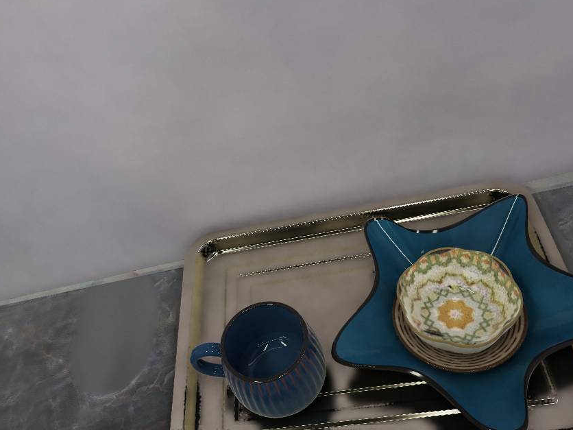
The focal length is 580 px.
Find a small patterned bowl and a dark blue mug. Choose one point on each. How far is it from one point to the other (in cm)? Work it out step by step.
Small patterned bowl: at (468, 293), depth: about 48.5 cm
Dark blue mug: at (257, 365), depth: about 51.2 cm
Gap across the image: about 18.8 cm
Depth gap = 51.2 - 48.5 = 2.7 cm
Distance = sqrt(gap across the image^2 + depth gap^2) = sqrt(18.8^2 + 2.7^2) = 19.0 cm
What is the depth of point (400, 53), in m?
0.48
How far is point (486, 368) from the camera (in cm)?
43.5
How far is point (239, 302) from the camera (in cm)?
57.1
